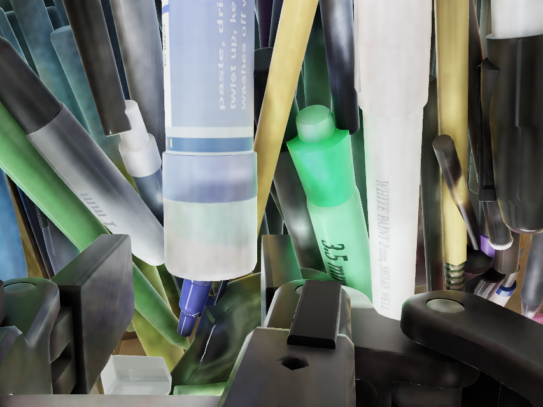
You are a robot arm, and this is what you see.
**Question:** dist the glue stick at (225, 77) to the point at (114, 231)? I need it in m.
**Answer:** Roughly 0.052 metres

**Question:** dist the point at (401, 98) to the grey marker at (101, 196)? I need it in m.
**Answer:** Roughly 0.077 metres

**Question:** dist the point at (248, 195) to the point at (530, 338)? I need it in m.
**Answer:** Roughly 0.075 metres

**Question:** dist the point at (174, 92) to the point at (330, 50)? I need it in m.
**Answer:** Roughly 0.039 metres

